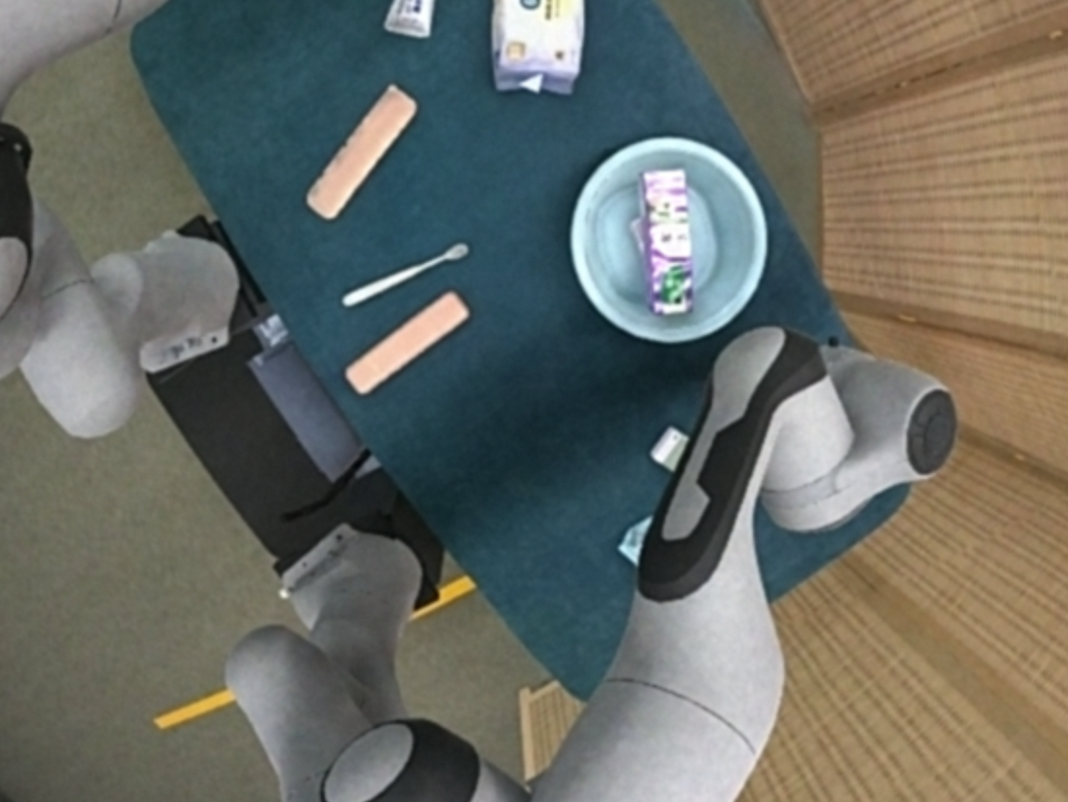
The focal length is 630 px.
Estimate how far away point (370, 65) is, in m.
0.80
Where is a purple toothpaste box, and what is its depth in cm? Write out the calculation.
Pixel: (668, 285)
Opposite edges: (660, 171), (671, 313)
Size in pixels = sqrt((671 - 660)**2 + (313 - 171)**2) = 142 px
True size ~ 18.1 cm
Depth = focal length * true size / size in pixels = 630 * 18.1 / 142 = 80.3 cm
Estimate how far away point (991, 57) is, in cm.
83.6
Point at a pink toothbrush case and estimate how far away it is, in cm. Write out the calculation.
Pixel: (421, 328)
Opposite edges: (352, 383), (461, 301)
Size in pixels = sqrt((461 - 352)**2 + (383 - 301)**2) = 136 px
True size ~ 19.0 cm
Depth = focal length * true size / size in pixels = 630 * 19.0 / 136 = 88.0 cm
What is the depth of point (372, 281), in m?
0.84
